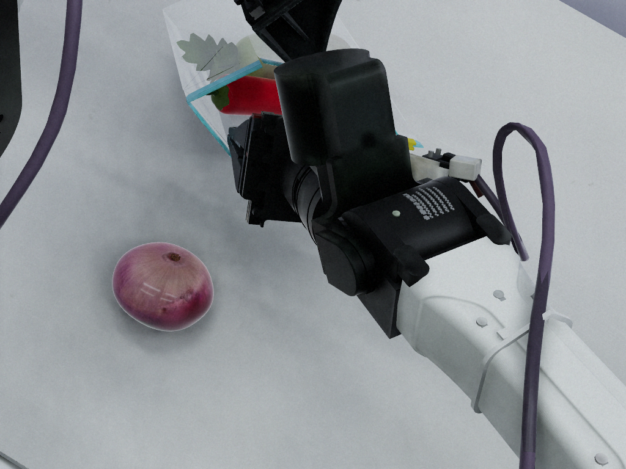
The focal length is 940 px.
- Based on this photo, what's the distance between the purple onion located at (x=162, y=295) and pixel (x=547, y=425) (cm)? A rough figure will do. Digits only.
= 38
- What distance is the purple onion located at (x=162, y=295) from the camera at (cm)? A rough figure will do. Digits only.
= 73
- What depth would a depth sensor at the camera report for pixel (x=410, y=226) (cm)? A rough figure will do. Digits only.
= 50
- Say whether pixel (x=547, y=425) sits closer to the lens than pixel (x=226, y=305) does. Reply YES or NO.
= YES.
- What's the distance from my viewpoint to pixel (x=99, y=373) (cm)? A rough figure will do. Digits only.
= 76
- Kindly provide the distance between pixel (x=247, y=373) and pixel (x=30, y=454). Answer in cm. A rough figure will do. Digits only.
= 18
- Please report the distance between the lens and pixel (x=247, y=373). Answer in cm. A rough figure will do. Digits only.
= 78
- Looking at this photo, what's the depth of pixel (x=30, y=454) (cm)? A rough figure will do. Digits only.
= 72
